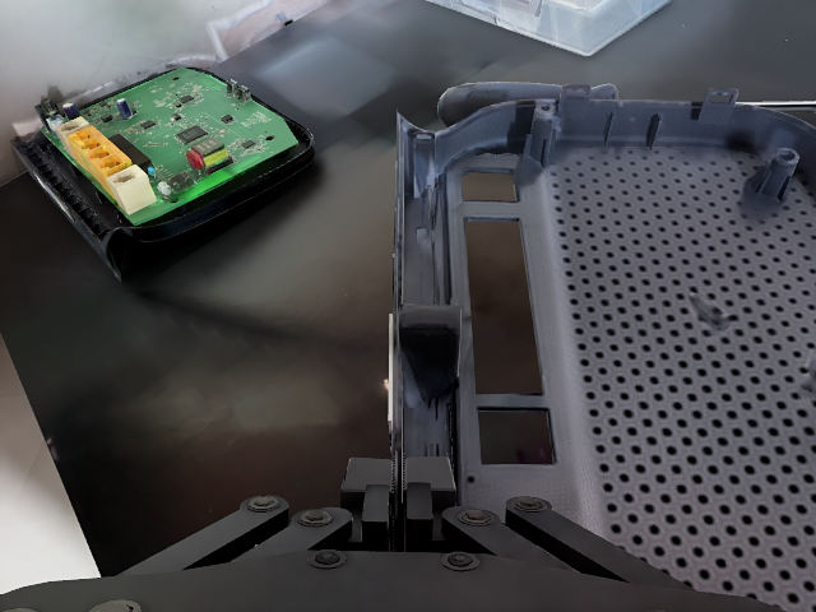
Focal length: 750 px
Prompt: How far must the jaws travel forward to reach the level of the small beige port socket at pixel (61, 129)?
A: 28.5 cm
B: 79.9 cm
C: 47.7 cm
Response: A: 28.5 cm

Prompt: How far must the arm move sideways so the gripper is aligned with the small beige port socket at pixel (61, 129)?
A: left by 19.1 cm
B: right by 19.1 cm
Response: A: left by 19.1 cm

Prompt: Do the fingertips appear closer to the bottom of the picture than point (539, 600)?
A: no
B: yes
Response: A: no

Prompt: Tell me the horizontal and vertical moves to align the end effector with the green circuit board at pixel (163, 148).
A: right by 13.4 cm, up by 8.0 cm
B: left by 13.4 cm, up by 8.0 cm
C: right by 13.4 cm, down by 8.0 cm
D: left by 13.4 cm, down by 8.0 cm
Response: B: left by 13.4 cm, up by 8.0 cm

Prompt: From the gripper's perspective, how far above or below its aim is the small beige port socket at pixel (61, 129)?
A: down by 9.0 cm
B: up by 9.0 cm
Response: B: up by 9.0 cm

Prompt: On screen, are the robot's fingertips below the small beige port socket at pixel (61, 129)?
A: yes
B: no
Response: A: yes

